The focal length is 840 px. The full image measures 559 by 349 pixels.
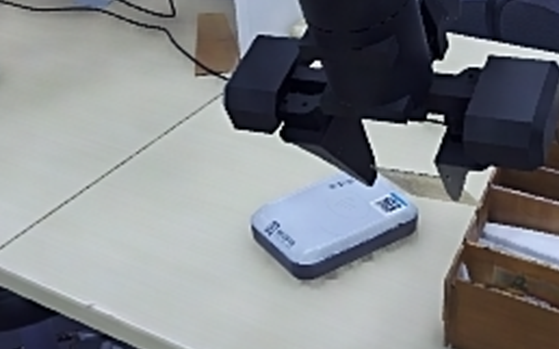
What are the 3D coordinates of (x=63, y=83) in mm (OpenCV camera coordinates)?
(-255, -109, 1016)

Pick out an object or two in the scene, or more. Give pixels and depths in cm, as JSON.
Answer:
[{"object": "light grey box", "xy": [334, 211], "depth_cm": 71.5}]

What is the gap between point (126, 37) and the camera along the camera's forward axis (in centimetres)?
111.9

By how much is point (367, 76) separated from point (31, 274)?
1.353ft

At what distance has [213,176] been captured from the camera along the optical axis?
822 mm

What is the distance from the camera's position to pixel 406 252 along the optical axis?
70.3cm

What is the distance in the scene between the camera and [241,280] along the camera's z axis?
0.690 metres

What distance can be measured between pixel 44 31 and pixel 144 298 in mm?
594

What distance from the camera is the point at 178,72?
1021 mm

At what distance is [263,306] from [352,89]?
0.281 metres

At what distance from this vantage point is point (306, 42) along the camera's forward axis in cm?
41.6

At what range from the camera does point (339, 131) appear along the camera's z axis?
1.615 feet

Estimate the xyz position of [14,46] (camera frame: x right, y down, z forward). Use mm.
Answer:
(-344, -168, 1118)

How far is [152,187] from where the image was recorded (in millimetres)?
814

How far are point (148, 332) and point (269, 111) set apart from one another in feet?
0.833
